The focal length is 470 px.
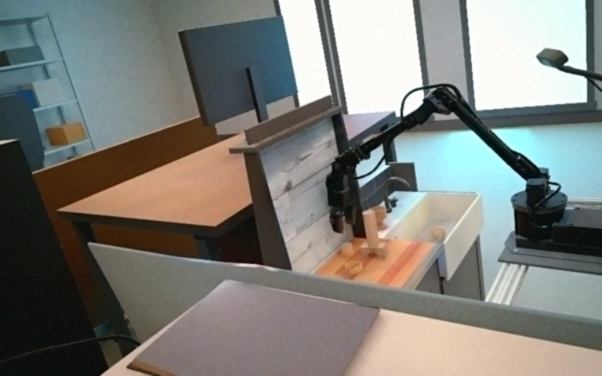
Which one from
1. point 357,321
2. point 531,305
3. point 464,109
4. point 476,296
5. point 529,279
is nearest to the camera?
point 357,321

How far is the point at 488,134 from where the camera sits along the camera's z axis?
90.9cm

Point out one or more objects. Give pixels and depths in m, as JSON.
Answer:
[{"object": "pale wooden block", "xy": [366, 253], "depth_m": 1.167}, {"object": "tall wooden cylinder", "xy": [369, 217], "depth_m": 1.122}]

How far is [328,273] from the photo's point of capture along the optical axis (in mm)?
1138

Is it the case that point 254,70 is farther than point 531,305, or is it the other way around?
point 254,70

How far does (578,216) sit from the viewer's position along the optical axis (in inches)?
34.99

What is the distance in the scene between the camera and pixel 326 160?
1185 mm

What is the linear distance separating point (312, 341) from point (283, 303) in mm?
113

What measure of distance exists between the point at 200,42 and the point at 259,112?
37.7 centimetres

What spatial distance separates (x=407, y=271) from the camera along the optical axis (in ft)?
3.52

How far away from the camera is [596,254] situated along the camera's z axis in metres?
0.85

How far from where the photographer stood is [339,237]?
1.24 metres

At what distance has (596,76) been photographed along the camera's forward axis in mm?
921

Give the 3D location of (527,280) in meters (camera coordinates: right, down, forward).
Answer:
(0.905, 0.369, 1.878)

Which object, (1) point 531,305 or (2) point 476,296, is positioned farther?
(1) point 531,305

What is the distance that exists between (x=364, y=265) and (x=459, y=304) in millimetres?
524

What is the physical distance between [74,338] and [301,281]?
0.86 m

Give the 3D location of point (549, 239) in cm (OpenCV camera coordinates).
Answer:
(47.6, 9.9, 90.1)
